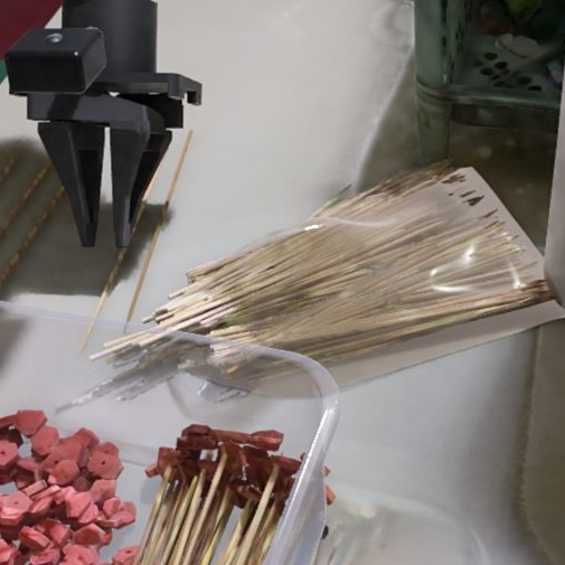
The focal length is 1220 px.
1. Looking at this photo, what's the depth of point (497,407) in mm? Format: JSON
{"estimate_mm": 650}
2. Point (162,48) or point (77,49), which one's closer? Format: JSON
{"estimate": "point (77,49)"}
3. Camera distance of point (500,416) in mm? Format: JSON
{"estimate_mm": 645}
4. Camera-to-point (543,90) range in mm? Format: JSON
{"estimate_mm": 790}
